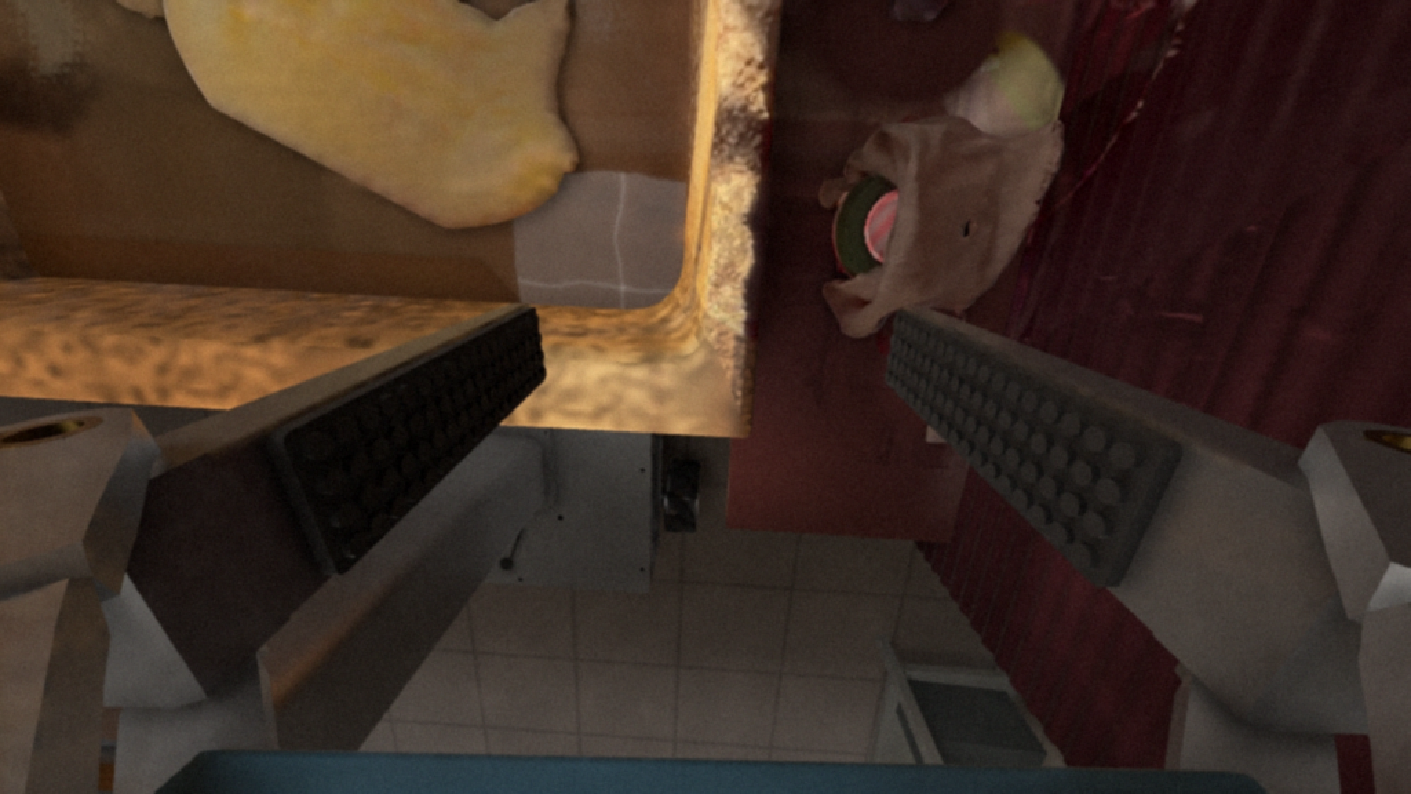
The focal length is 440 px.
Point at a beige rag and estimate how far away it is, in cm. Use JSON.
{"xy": [984, 174], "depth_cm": 30.2}
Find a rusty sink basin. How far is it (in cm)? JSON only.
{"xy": [710, 385], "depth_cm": 24.3}
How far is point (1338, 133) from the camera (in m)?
0.190
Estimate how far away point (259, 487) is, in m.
0.047
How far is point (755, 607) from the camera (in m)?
1.323
